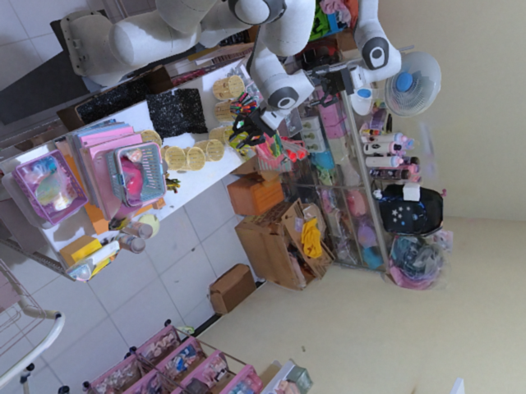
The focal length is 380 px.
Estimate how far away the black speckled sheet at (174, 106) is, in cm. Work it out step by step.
Actual size ≈ 16.3 cm
Edges: (171, 90), (181, 134)
Size in pixels = √((181 − 171)² + (134 − 90)²) = 45 px
Distance from the camera = focal length × actual size ÷ size in pixels = 380 × 16.3 ÷ 45 = 137.6 cm
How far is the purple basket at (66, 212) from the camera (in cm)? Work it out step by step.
Actual size ≈ 11.0 cm
Edges: (33, 197), (72, 171)
Size in pixels = √((72 − 33)² + (197 − 171)²) = 47 px
Distance from the camera = focal length × actual size ÷ size in pixels = 380 × 11.0 ÷ 47 = 88.9 cm
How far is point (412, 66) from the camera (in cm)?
207.6
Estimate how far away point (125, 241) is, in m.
1.21
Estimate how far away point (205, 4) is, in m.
0.80
